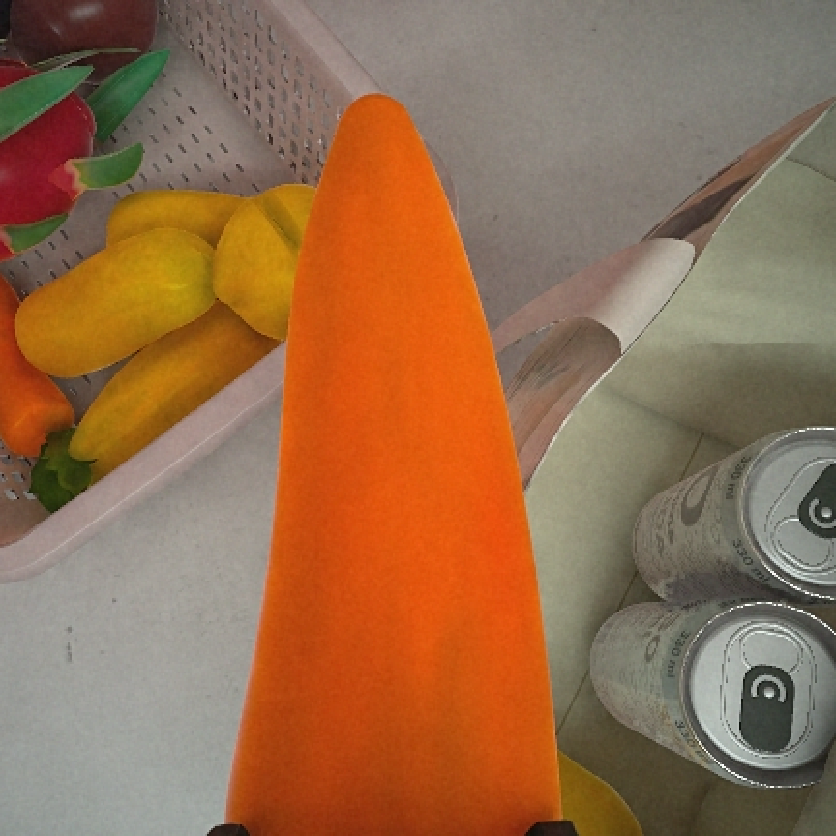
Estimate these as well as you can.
Prompt: quick check: the red dragon fruit at (10, 142) left or right of the tool tip
Response: My answer: left.

Prompt: Please report the distance between the fingertips and the plastic basket at (20, 550). I need it in centimeters.
Response: Looks like 28.5 cm.

Prompt: Give me the depth of the silver can at (771, 521). I need it in centimeters.
Response: 27.8 cm, roughly.

Prompt: If the end effector travels 78 cm straight along where it's pointed, does it stop short of the red dragon fruit at (10, 142)?
Response: no

Prompt: In which direction and by how much should the end effector translate sideways to align with the silver can at (771, 521) in centimeters?
Response: Looks like 12.8 cm right.

Prompt: Compute the distance along the gripper's forward axis from the finger tips to the yellow elongated food at (163, 273). I need it in centimeters.
Response: 31.5 cm.

Prompt: Relative to the gripper, how far over to the left or right is the yellow elongated food at (163, 273) in centimeters?
Response: For the yellow elongated food at (163, 273): 8.3 cm left.

